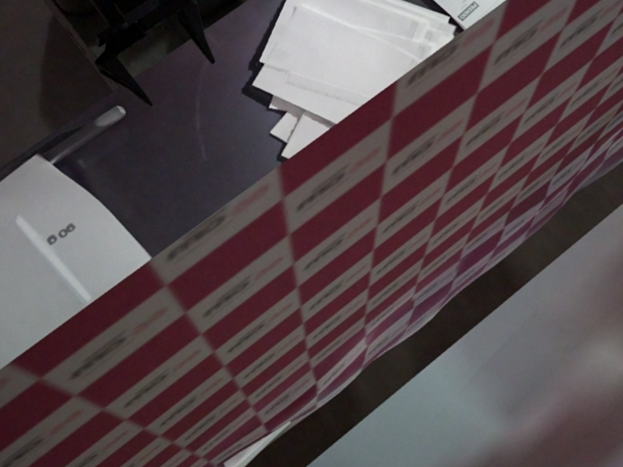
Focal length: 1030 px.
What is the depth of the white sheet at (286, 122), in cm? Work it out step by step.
True size ≈ 5.2 cm
Edge pixels: (279, 137), (296, 105)
Size in pixels = √((296 − 279)² + (137 − 105)²) = 36 px
Distance = focal length × true size ÷ size in pixels = 1030 × 5.2 ÷ 36 = 148.8 cm
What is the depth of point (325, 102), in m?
1.402
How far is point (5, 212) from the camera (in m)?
1.302
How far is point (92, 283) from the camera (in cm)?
127.6
